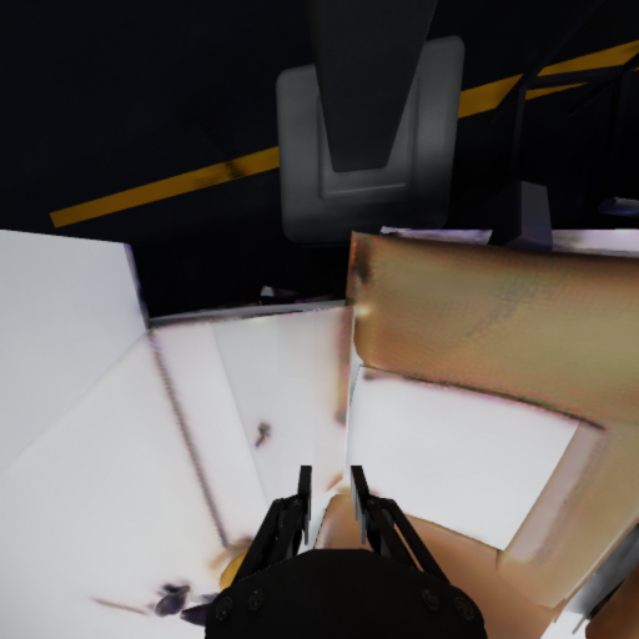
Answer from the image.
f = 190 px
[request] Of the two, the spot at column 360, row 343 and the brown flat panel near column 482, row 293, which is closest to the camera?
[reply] The brown flat panel near column 482, row 293.
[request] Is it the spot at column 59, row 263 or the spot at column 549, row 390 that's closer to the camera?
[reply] The spot at column 549, row 390.
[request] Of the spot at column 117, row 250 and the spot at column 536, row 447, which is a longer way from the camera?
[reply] The spot at column 117, row 250.
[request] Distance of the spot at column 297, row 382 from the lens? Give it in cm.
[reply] Approx. 24.3 cm.
